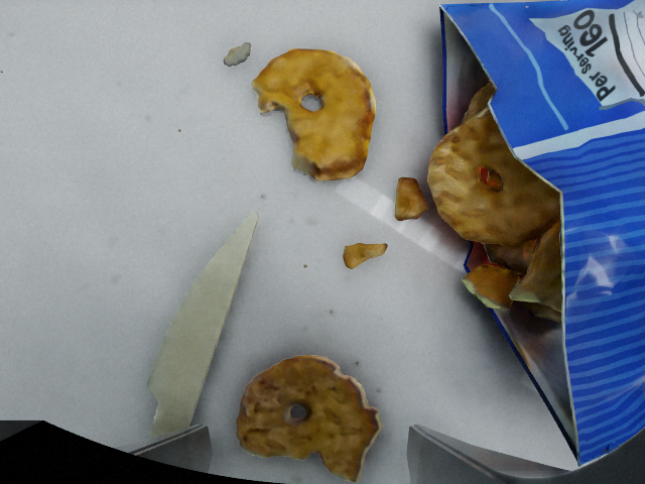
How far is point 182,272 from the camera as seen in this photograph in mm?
150

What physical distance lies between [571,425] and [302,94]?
0.12 meters

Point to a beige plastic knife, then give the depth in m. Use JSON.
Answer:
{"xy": [172, 394], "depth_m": 0.144}

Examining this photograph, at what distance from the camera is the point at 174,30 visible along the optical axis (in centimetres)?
15.4

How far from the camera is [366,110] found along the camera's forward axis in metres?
0.15

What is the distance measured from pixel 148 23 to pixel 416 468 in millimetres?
153

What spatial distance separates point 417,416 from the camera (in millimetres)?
146

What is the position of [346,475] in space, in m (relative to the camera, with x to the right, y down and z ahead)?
(0.007, 0.070, 0.142)

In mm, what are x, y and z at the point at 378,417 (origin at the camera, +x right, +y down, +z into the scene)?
(17, 53, 142)

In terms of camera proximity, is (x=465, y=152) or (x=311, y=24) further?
(x=311, y=24)

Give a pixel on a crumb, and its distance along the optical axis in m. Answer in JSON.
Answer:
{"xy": [233, 58], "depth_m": 0.150}

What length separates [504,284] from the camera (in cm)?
13.6

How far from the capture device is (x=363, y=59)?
0.500 feet

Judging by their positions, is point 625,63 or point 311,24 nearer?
point 625,63

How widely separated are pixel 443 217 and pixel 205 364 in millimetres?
83

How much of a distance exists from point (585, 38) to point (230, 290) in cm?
12.1

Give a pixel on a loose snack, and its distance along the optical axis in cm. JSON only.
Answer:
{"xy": [336, 410], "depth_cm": 14.1}

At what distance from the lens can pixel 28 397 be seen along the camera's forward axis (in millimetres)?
148

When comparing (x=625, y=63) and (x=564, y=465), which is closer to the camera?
(x=625, y=63)

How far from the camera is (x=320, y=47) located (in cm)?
15.3
